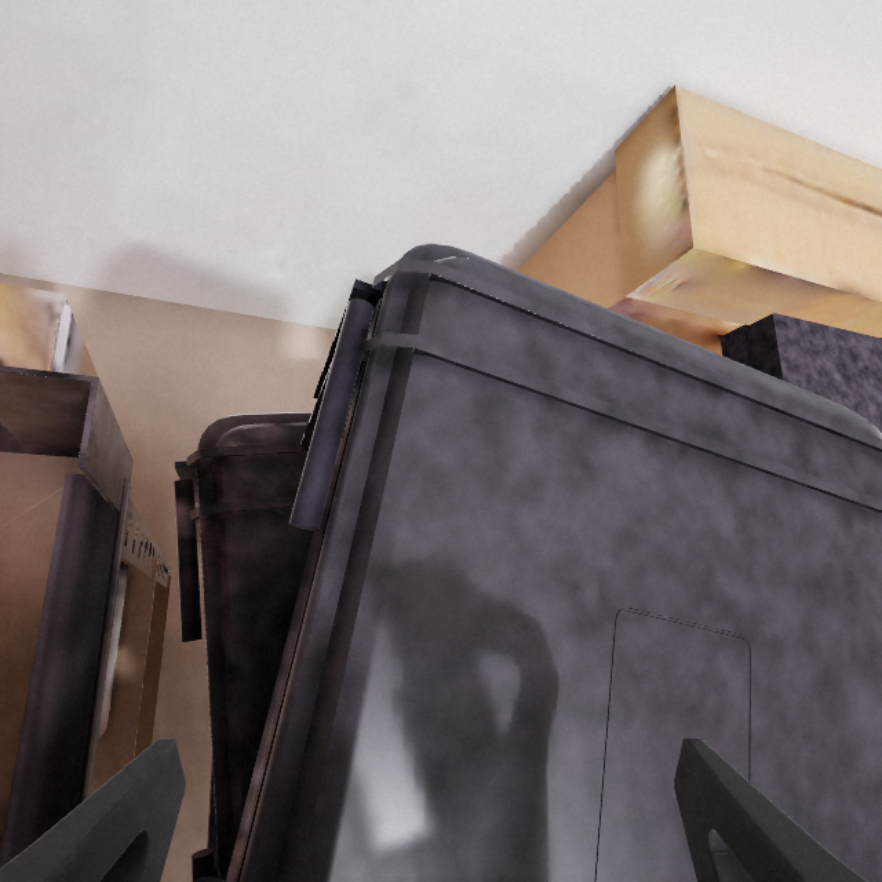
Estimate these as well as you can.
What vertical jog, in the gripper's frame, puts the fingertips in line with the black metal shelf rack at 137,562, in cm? Down 15.9 centimeters.
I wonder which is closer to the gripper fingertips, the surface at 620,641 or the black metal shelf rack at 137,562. The surface at 620,641.
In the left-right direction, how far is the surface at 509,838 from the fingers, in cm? Right 1.8 centimeters.
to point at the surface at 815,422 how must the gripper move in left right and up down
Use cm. Right 13.4 centimeters, then up 2.8 centimeters.
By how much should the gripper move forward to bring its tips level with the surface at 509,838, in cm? Approximately 0.7 centimeters.
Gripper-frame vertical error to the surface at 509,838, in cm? Down 3.4 centimeters.
